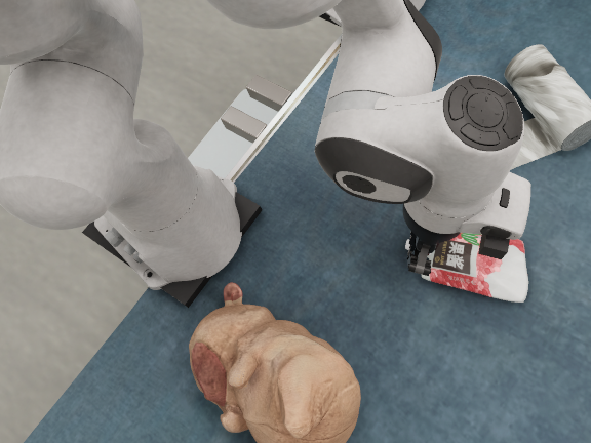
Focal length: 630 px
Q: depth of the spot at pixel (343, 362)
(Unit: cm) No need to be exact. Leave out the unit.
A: 69
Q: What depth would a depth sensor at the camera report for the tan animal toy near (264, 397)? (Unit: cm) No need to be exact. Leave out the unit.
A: 68
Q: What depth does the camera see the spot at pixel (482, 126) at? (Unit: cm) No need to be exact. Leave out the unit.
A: 50
